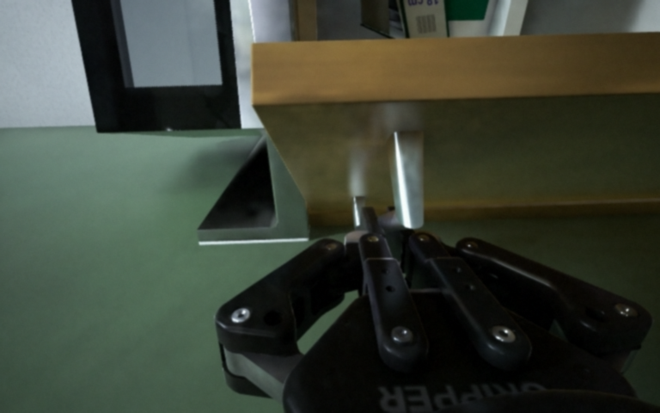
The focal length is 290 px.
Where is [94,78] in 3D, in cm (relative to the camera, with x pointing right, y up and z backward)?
(-33.8, 18.3, -41.1)

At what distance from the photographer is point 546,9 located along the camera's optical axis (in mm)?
494

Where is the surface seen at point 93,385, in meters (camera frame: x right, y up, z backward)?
(-0.172, -0.130, -0.209)

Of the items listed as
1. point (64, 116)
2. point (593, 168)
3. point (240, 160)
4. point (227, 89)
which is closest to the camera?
point (593, 168)

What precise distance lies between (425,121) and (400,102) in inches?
0.73

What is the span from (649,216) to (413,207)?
1.640 feet

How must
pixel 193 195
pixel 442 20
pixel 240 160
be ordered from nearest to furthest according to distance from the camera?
pixel 442 20, pixel 193 195, pixel 240 160

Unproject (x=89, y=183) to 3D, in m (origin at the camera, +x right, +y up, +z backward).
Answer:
(-0.456, 0.043, -0.544)

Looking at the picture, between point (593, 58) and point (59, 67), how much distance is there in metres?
1.322

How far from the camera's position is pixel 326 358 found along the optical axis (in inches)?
2.86

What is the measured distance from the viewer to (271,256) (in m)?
0.336

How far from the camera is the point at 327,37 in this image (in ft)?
2.519

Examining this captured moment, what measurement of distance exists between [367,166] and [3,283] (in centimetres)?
41.2

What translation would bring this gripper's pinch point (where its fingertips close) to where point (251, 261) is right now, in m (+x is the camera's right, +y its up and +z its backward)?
(-0.119, -0.054, -0.157)

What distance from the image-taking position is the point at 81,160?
0.669m

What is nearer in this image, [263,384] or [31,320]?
[263,384]

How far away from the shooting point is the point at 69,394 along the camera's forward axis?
8.00 inches

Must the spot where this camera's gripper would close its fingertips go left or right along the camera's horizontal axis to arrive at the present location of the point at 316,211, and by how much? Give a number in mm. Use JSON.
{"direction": "left", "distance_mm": 47}

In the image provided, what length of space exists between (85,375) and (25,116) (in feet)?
4.061

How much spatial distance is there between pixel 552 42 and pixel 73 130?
4.161ft

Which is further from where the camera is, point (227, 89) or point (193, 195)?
point (193, 195)

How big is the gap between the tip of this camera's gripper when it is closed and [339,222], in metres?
0.220

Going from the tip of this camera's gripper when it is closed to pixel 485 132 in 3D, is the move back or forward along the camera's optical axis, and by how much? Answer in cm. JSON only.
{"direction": "back", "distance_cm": 6.3}

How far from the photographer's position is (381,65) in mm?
81

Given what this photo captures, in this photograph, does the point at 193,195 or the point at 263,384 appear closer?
the point at 263,384

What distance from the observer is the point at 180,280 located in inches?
11.99

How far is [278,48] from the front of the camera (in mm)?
81
